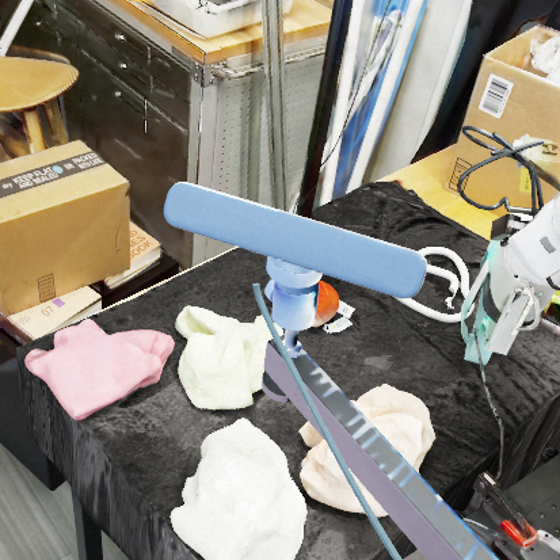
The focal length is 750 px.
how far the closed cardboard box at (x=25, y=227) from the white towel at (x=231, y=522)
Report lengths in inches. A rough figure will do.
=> approx. 35 in
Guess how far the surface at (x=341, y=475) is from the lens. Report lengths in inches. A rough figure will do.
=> approx. 38 in
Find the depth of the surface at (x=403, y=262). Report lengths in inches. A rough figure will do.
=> approx. 18 in
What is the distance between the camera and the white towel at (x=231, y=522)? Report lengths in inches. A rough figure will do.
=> approx. 36 in
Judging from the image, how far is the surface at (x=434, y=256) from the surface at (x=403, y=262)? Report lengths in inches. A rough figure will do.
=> approx. 41 in
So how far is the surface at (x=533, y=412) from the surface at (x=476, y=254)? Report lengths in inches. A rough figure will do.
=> approx. 16 in
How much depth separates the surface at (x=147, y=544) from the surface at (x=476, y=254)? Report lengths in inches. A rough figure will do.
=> approx. 18 in
